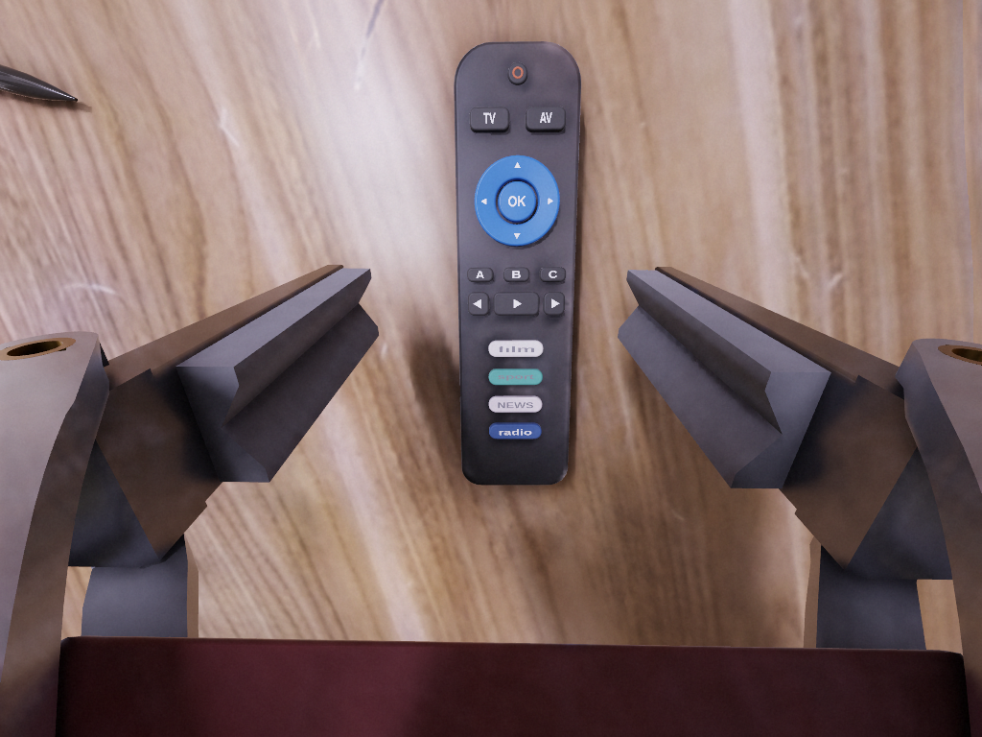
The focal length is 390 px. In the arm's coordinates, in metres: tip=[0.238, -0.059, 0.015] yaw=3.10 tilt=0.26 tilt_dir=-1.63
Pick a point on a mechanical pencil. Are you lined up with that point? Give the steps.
Mechanical pencil: at (42, 89)
Going straight down, the gripper lands at: (498, 294)
Error right in the picture ≈ -0.150 m
Error up in the picture ≈ 0.065 m
Picture right, in the arm's axes = (cos(yaw), sin(yaw)) = (cos(3.10), sin(3.10)) = (-0.999, 0.042)
Picture up, in the arm's axes = (-sin(yaw), cos(yaw)) = (-0.042, -0.999)
Move = error right × picture right + error up × picture up = -0.150 × (-0.999, 0.042) + 0.065 × (-0.042, -0.999) = (0.147, -0.071) m
Goal = tip + move = (0.238, -0.059) + (0.147, -0.071) = (0.385, -0.130) m
Length of the move = √(0.147² + (-0.071)²) = 0.163 m
Lined up (within 0.02 m)? 0.163 ≥ 0.02, so no
